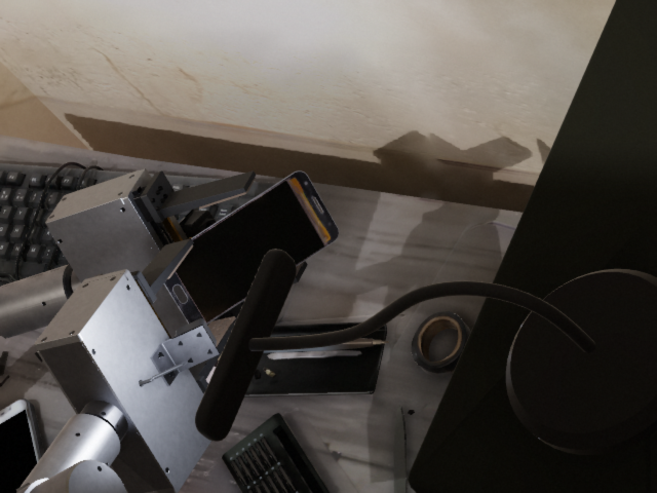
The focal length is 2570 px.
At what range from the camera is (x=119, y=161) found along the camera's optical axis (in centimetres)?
238.2

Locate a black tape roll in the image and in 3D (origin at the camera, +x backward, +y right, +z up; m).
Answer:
(431, 369), at (-2.083, 0.084, -0.099)

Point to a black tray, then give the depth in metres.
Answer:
(340, 377), 2.137 metres

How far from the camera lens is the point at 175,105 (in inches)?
97.45

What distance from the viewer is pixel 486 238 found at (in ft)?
7.03

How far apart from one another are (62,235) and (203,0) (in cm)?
27.6

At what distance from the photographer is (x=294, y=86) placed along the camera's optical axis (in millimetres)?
2308

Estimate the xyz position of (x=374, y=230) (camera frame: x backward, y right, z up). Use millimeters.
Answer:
(-2202, 39, 14)

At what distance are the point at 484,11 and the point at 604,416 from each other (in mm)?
530

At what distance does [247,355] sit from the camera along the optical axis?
69.94 inches

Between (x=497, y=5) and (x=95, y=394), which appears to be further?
(x=497, y=5)

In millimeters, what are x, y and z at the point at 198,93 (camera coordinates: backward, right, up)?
(-2422, -122, 144)

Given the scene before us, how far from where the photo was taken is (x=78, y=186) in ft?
7.68

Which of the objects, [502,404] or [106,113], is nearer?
[502,404]

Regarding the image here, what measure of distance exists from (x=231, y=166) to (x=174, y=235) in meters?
0.51

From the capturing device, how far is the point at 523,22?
2.00 metres

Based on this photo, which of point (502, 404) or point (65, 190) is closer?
point (502, 404)

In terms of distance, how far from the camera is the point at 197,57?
234.0 centimetres

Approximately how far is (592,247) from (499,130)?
0.56 metres
